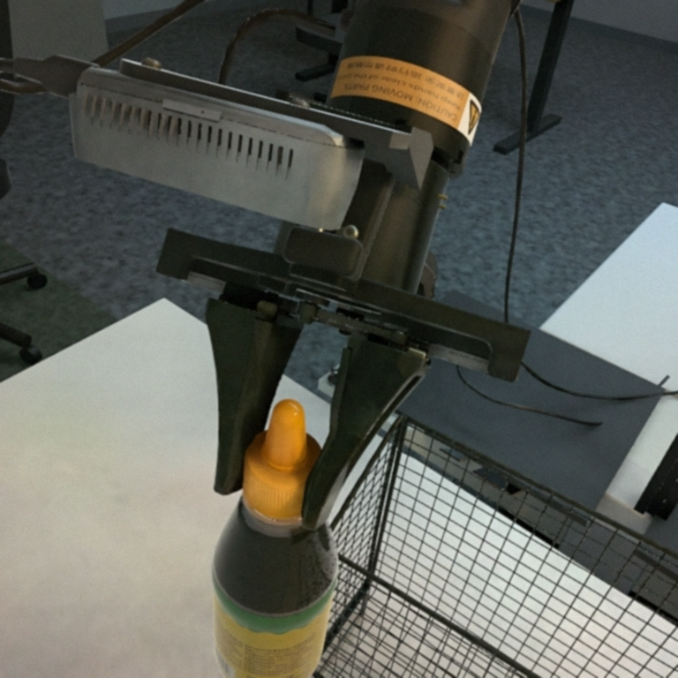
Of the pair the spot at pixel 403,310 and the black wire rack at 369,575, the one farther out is the black wire rack at 369,575.
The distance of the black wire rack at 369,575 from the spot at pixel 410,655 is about 8.3 inches.
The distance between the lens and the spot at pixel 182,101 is 6.9 inches.
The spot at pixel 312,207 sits 6.9 inches from the camera.
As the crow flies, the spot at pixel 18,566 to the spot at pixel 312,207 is 21.2 inches.
